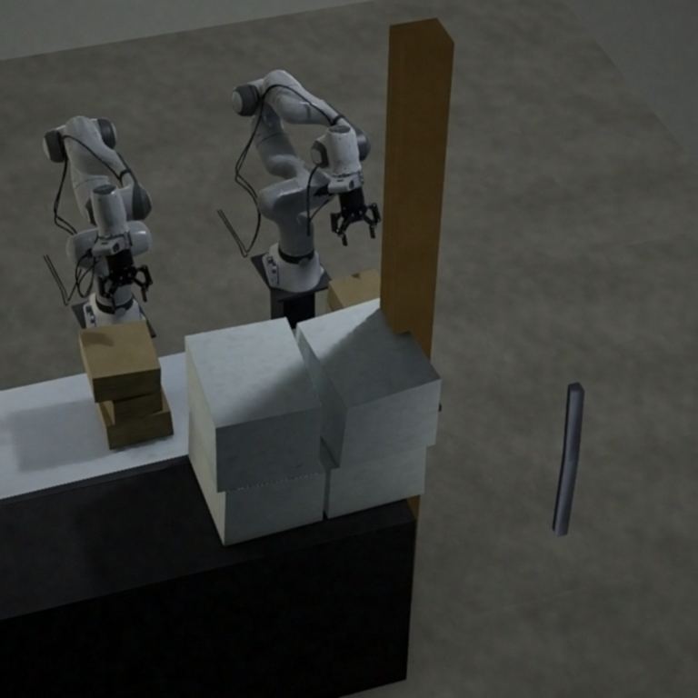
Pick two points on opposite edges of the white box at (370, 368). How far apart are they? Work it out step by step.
Physical size ~ 43.0 cm
Edges: (353, 306), (394, 454)
Size in the image = sqrt((394 - 353)**2 + (454 - 306)**2) = 154 px
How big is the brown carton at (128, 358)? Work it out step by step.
Physical size ~ 21.0 cm
Edges: (84, 366), (156, 353)
Size in the image = sqrt((156 - 84)**2 + (366 - 353)**2) = 73 px
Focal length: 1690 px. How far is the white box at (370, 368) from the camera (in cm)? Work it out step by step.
Depth = focal length * physical size / size in the image = 1690 * 43.0 / 154 = 471.9 cm
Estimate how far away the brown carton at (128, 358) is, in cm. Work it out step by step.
Depth = focal length * physical size / size in the image = 1690 * 21.0 / 73 = 486.2 cm
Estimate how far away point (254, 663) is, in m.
4.927
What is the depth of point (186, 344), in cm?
457.2
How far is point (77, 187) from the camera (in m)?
5.072
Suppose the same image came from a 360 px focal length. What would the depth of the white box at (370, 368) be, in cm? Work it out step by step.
Depth = focal length * physical size / size in the image = 360 * 43.0 / 154 = 100.5 cm
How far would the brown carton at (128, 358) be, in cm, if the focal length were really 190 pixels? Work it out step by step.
Depth = focal length * physical size / size in the image = 190 * 21.0 / 73 = 54.7 cm
